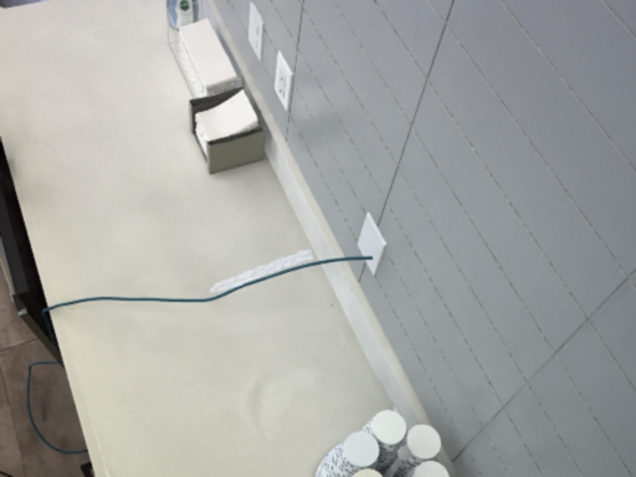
Query: distance camera the napkin holder at (225, 148)
(in metres) A rough figure will do. Answer in JSON.
Result: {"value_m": 1.7}
Query: Estimate how far from the lens the spot at pixel (483, 209) is. (in metres) A rough figure will do. Answer in JSON.
Result: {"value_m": 1.0}
Query: depth check: the spot at pixel (235, 379) beyond the spot at pixel (32, 108)? Answer in JSON.
Result: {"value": false}
Query: Please report the distance between the lens and the paper towel holder at (219, 59). (in metres) A rough figure will do. Answer in JSON.
Result: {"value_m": 1.8}
Query: Estimate the distance between the camera and the spot at pixel (431, 328). (in metres) A rough figure will do. Answer in JSON.
Result: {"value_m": 1.3}
